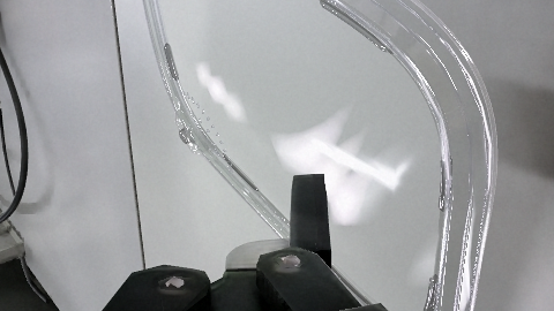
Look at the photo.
| distance camera to the spot at x=522, y=9 | 17.9 cm |
| depth at the spot at x=95, y=177 | 52.1 cm |
| the spot at x=236, y=294 depth estimate | 12.5 cm |
| relative depth the spot at x=87, y=141 wrt the spot at x=165, y=244 | 8.9 cm |
| the spot at x=534, y=182/the spot at x=37, y=164 farther from lens | The spot at x=37, y=164 |
